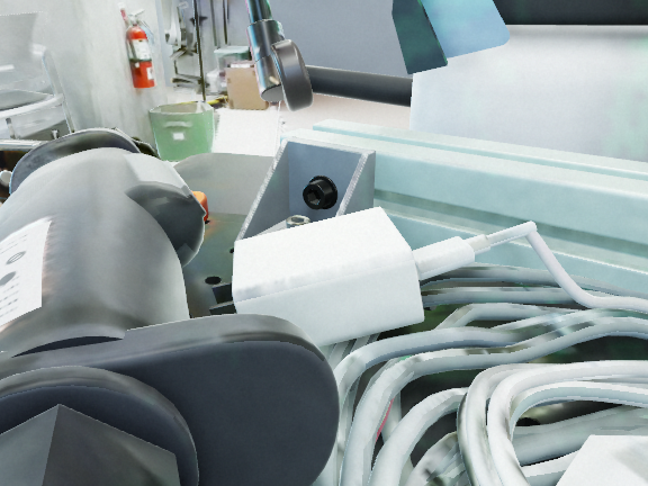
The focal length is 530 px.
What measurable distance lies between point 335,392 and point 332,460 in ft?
0.11

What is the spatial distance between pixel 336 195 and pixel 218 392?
5.99 inches

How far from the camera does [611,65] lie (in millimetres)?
233

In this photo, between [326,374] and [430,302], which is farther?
[430,302]

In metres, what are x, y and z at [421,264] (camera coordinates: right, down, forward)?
(0.027, 0.006, 0.148)

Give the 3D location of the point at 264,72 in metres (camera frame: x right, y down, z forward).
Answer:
(-0.046, -0.133, 0.410)

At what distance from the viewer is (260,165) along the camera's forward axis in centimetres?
36.2

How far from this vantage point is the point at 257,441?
0.07 metres

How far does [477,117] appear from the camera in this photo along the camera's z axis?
242mm

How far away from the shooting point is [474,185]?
0.18 meters

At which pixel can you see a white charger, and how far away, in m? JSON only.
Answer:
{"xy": [338, 298], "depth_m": 0.137}

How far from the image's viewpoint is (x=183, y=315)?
3.50 inches

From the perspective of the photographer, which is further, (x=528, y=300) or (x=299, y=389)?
(x=528, y=300)

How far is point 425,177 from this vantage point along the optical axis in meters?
0.19

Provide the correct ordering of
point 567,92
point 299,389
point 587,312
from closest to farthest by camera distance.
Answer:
point 299,389 < point 587,312 < point 567,92

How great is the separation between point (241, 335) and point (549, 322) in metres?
0.10

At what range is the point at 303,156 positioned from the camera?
211 millimetres

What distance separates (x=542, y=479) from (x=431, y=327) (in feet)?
0.20
